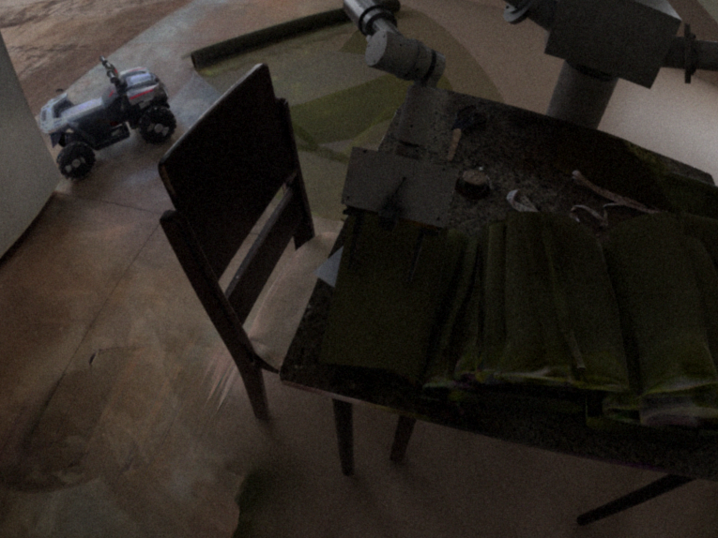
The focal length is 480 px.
the spot at (251, 467) depth estimate	4.2 feet
camera range to the brown wooden chair at (248, 155)	2.9 feet
which farther the toy quad bike at (71, 129) vs the spot at (5, 440)	the toy quad bike at (71, 129)
the spot at (79, 507) depth	3.8 feet
depth to the spot at (681, 481)	2.4 feet
